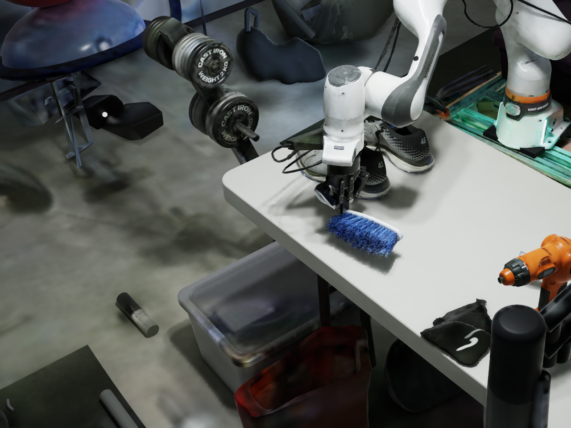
Question: What's the camera depth reading for the black glove at <465, 348>, in m? Number only.
Answer: 1.69

Question: Estimate depth: the adjustable dumbbell at <203, 54>. Answer in m. Number only.
Answer: 2.30

Question: Please identify which of the spot at pixel <170, 297> and the spot at pixel <183, 191> is nearest the camera.
Answer: spot at pixel <170, 297>

Question: Report the depth value at the spot at pixel <75, 204>. Answer in m. Number only.
Answer: 3.68

Question: distance from camera to the spot at pixel <173, 368>, in m? Number only.
Answer: 2.91

